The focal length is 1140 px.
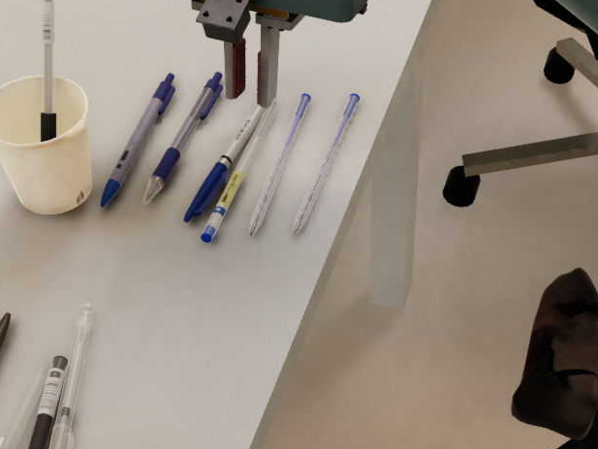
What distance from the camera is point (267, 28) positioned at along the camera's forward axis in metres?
0.76

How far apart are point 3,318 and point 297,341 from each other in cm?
18.1

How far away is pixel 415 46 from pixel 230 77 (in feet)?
0.57

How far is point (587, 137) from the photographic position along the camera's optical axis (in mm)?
1726

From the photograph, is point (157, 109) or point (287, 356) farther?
point (157, 109)

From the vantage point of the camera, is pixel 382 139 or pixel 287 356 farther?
pixel 382 139

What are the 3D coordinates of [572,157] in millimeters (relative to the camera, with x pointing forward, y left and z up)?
(1726, -414, 101)

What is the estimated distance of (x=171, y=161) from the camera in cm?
78.5

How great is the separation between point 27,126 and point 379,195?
2.548ft

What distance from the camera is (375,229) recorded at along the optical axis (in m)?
1.55

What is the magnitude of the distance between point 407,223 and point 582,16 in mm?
1188

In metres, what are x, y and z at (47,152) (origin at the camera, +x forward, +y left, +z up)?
(0.720, 0.158, 0.045)

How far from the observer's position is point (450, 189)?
5.802 ft

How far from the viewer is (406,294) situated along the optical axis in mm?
1648

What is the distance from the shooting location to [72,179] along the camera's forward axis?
2.462ft

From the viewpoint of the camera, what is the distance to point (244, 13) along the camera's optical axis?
0.72 metres
